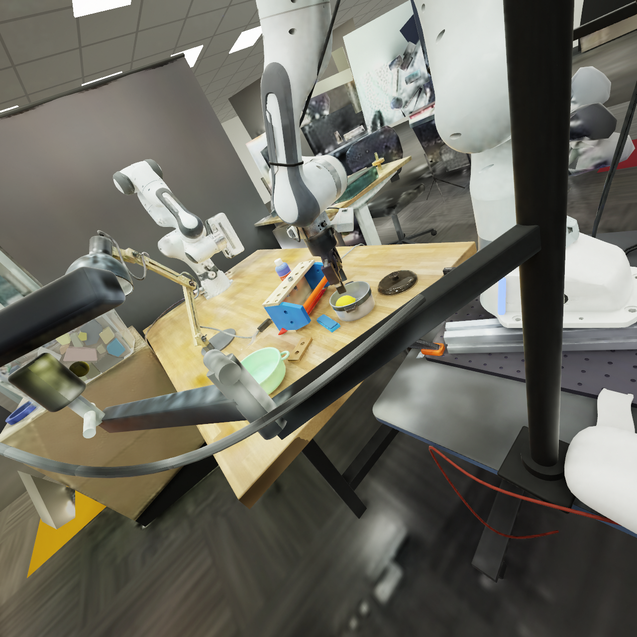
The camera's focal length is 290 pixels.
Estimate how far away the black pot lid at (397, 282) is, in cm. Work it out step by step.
True span ≈ 12.2 cm
Edge pixels: (378, 292), (415, 273)
Span in pixels = √((415 − 378)² + (292 − 273)²) = 42 px
Distance from the camera = focal length × true span / span in pixels = 290 × 12.2 / 42 = 84.2 cm
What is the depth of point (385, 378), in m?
1.638
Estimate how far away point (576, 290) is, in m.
0.422
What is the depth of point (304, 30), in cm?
42.5
